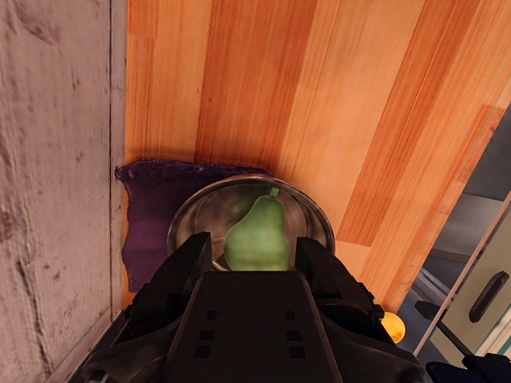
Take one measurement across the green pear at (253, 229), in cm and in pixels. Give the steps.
Real size ≈ 3.2 cm
Edges: (230, 229), (284, 229)
Size in the image = 284 - 230 = 54 px
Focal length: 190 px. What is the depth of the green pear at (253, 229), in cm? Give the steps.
Distance = focal length · real size / size in the image = 190 · 3.2 / 54 = 11.3 cm
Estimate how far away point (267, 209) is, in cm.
11.1
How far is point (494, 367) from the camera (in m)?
0.187
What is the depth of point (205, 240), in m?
0.108
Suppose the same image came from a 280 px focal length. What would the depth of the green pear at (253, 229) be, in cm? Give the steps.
Distance = focal length · real size / size in the image = 280 · 3.2 / 54 = 16.6 cm
